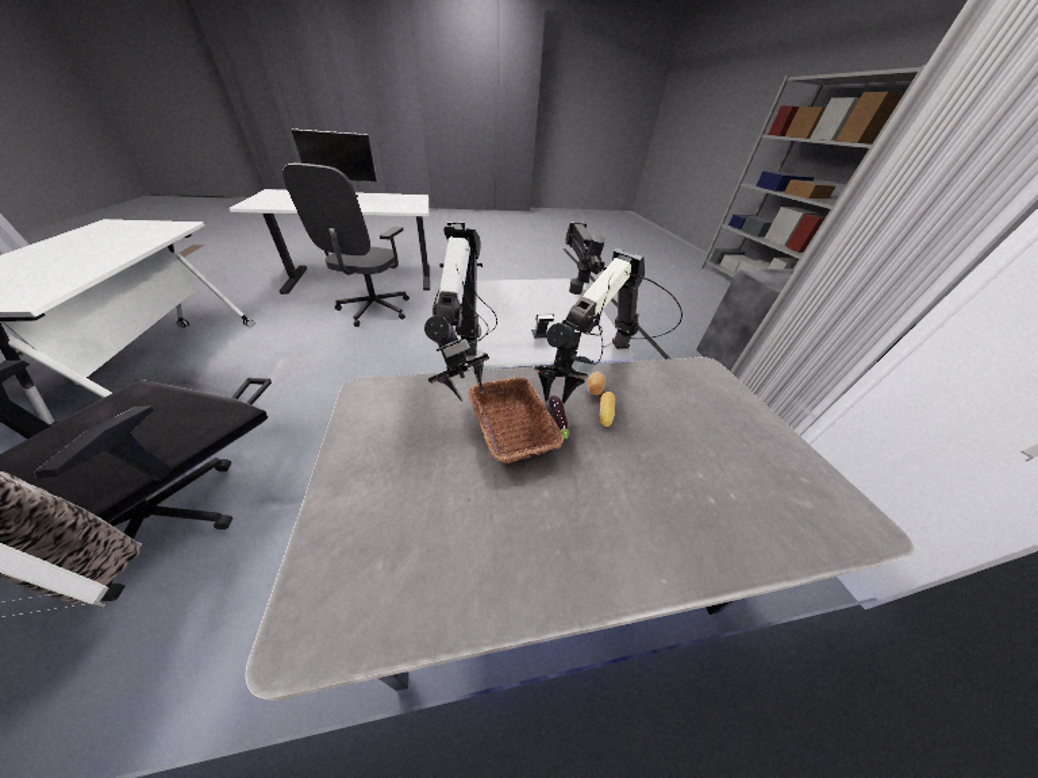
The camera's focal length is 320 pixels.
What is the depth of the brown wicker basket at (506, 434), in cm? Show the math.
Physical size ≈ 19.5 cm
Edge pixels: (481, 429), (544, 406)
Size in pixels = sqrt((544 - 481)^2 + (429 - 406)^2) = 67 px
Distance = focal length * physical size / size in pixels = 320 * 19.5 / 67 = 93.1 cm
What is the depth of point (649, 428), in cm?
95.6
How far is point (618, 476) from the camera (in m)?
0.82
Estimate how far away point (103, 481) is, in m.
1.03
